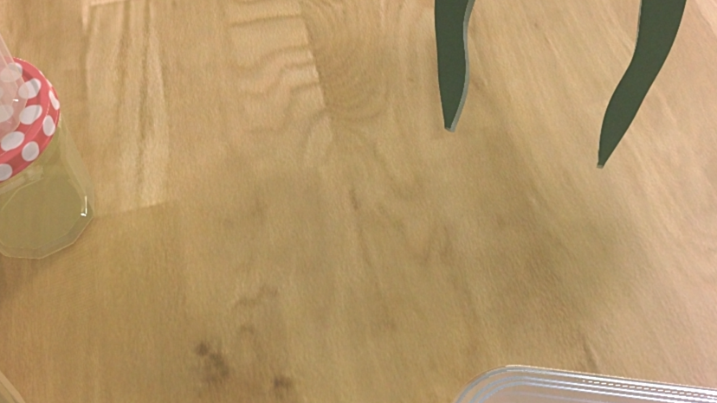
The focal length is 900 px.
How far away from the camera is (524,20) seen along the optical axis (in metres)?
0.597

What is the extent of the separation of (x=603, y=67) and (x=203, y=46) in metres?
0.267

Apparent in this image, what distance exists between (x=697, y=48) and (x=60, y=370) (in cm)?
43.0

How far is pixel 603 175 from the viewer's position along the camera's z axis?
523mm

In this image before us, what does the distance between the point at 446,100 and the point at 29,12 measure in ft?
1.169

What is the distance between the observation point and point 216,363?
18.95 inches

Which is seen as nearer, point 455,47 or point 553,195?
point 455,47

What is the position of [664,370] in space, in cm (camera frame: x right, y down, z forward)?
(15.5, 8.6, 45.4)

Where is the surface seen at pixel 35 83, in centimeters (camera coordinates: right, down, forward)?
(-17.1, -6.3, 47.6)

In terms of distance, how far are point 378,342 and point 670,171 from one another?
19.8cm

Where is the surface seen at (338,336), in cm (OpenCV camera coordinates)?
(-1.1, 7.3, 48.3)

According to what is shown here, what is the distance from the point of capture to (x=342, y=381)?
46.8cm

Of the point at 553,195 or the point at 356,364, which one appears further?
the point at 553,195

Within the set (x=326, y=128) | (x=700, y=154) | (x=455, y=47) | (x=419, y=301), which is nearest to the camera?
(x=455, y=47)

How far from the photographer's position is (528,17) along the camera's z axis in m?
0.598

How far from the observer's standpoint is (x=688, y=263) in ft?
1.595

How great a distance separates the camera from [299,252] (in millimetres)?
515

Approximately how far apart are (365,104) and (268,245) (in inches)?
4.56

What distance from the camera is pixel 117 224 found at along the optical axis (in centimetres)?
53.8

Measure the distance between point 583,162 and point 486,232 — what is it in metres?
0.075

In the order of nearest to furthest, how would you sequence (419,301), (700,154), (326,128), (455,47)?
(455,47)
(419,301)
(700,154)
(326,128)

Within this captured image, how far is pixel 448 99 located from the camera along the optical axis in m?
0.449

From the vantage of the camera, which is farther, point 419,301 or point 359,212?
point 359,212
